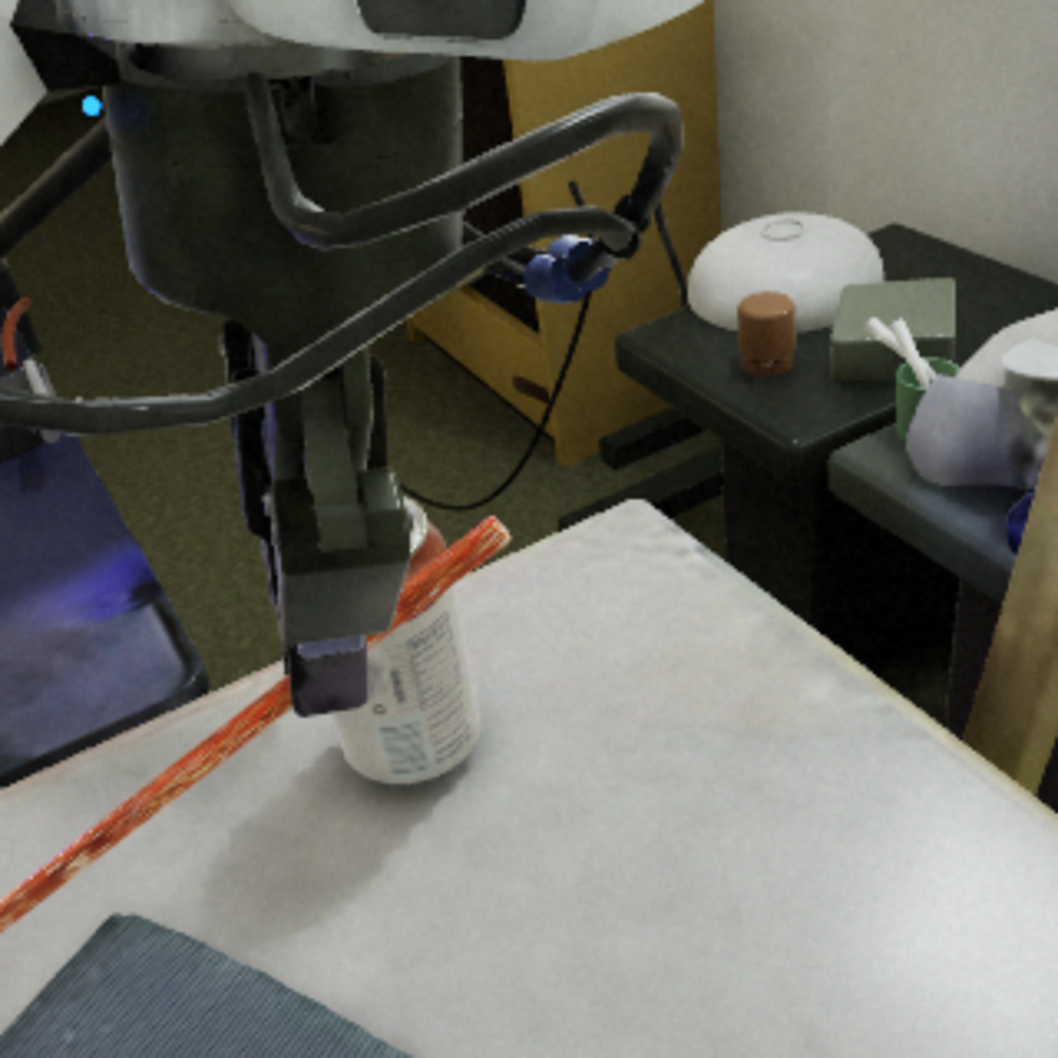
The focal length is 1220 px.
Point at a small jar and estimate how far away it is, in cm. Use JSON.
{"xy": [755, 312], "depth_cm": 129.0}
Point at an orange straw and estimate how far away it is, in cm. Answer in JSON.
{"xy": [123, 824], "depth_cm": 35.6}
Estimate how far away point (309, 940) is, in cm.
49.0
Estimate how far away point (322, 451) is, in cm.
25.6
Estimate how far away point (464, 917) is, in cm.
48.5
